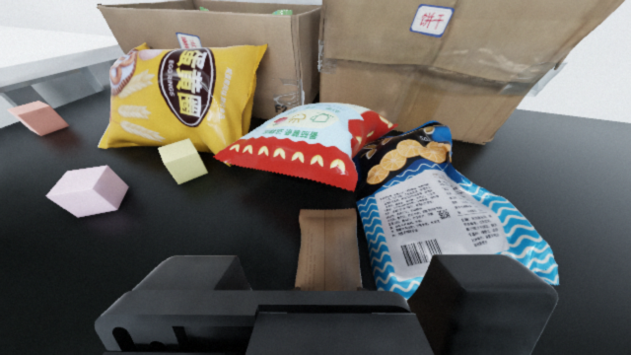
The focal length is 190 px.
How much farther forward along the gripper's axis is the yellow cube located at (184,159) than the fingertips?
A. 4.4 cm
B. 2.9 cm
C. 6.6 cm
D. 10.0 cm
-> D
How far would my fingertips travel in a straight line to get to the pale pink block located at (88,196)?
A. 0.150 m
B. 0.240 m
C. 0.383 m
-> B
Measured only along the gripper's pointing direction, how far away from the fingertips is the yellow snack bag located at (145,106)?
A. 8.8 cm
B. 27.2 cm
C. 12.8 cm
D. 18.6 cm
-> C
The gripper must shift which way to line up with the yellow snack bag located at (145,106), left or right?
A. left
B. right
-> A
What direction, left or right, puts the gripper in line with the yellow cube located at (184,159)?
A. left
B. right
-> A
